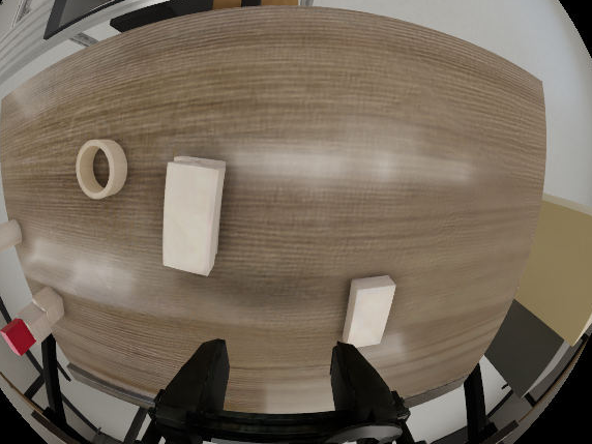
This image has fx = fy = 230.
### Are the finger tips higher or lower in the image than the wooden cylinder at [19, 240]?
Lower

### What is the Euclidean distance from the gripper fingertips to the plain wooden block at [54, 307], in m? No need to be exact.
0.26 m

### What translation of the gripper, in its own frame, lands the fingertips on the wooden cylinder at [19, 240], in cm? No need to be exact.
Left 31 cm, then up 3 cm, then forward 5 cm

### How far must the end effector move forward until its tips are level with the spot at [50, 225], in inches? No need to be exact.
2 in

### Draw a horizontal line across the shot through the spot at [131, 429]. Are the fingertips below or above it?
Above

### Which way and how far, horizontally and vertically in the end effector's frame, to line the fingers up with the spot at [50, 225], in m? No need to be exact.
Left 0.23 m, then up 0.05 m

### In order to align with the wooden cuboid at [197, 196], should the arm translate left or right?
Left

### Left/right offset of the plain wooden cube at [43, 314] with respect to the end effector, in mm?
Left 252 mm

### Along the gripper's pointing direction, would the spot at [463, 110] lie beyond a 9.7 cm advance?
No

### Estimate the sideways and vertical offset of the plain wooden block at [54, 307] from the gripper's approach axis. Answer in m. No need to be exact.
Left 0.25 m, then down 0.05 m

